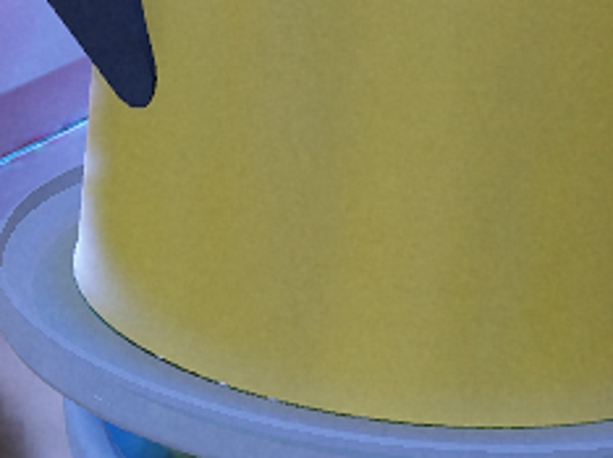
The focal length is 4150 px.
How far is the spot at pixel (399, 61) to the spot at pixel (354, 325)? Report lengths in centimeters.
3.0 cm
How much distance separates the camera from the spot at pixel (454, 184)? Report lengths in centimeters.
42.9 cm
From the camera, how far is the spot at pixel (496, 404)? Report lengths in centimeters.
43.8 cm
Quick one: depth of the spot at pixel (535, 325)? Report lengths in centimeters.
43.5 cm
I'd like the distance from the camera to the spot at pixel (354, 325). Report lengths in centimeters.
43.5 cm
